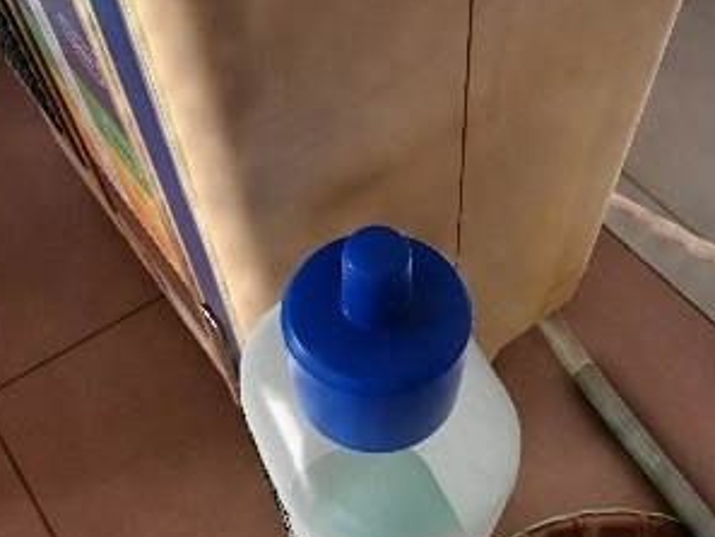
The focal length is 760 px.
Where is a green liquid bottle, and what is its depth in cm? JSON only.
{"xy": [451, 492], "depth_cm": 12.7}
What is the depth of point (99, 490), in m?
0.31
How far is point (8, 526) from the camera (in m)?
0.30
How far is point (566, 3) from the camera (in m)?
0.16
